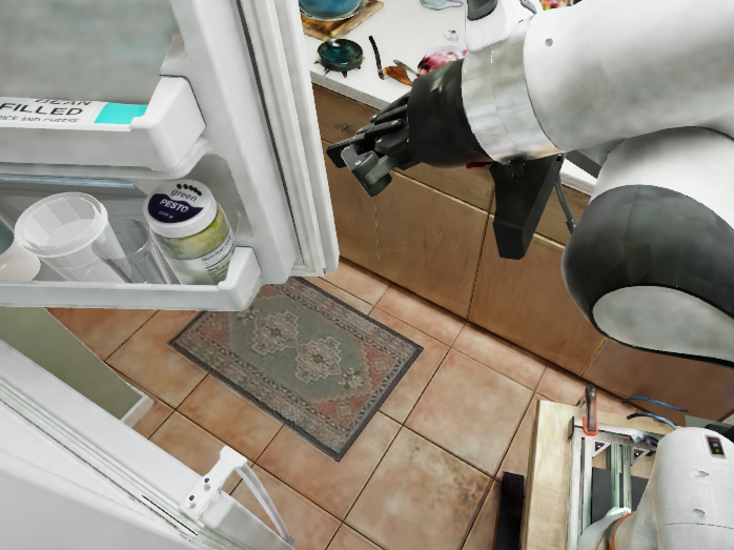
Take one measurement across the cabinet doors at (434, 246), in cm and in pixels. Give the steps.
True span ≈ 39.6 cm
Edges: (376, 221), (478, 266)
Apparent span = √((478 − 376)² + (266 − 221)²) = 111 px
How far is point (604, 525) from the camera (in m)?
0.867
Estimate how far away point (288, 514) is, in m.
1.568
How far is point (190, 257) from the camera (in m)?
0.585
